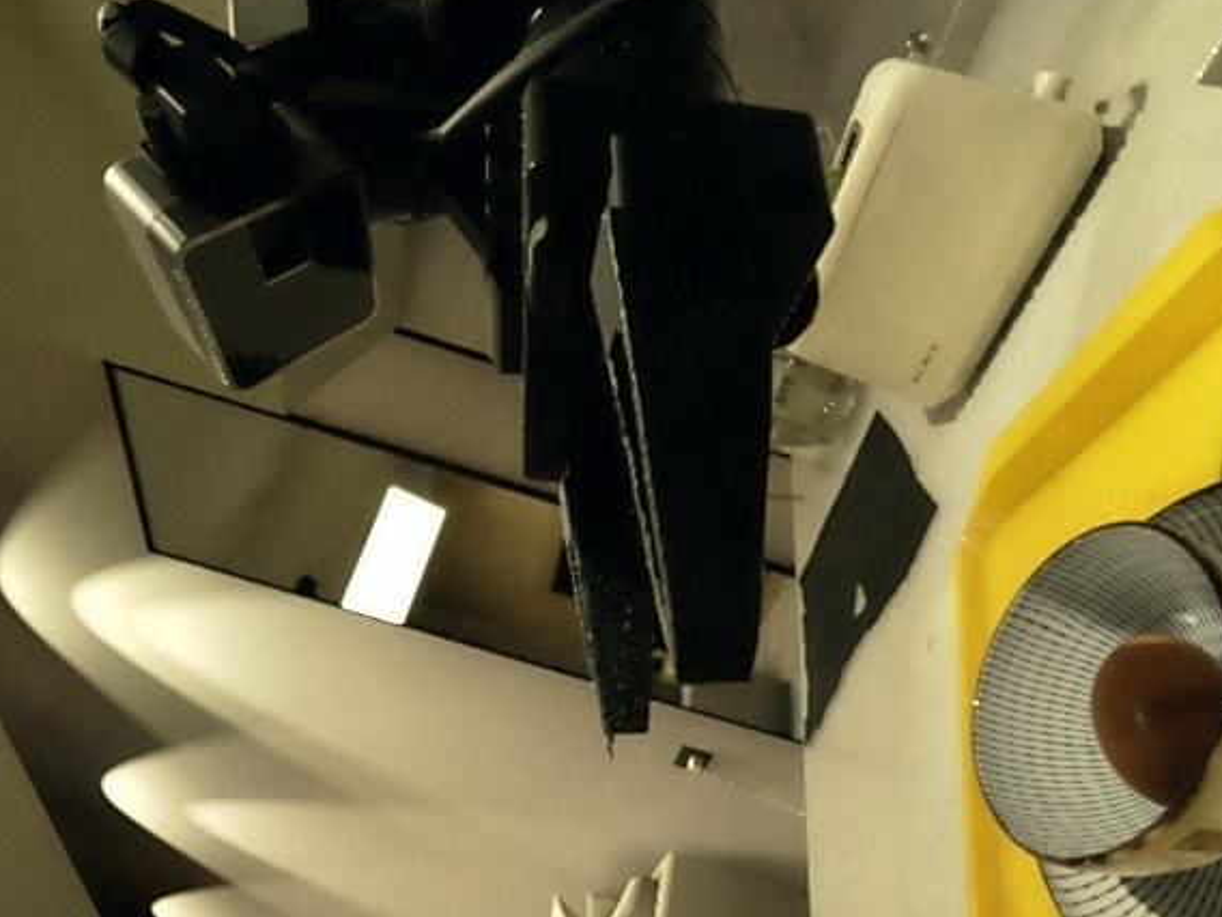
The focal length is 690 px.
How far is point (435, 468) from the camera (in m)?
1.40
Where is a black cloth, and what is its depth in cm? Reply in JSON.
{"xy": [870, 556], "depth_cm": 69.4}
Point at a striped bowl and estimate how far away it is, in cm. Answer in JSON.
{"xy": [1046, 814], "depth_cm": 25.3}
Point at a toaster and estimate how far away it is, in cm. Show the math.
Position in the image: (915, 181)
Edge pixels: (843, 182), (1040, 258)
Apparent size = √((1040 − 843)² + (258 − 182)²) = 211 px
True size ≈ 16.0 cm
Depth = focal length × true size ÷ apparent size = 690 × 16.0 ÷ 211 = 52.3 cm
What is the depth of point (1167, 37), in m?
0.46
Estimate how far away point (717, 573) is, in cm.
9.3
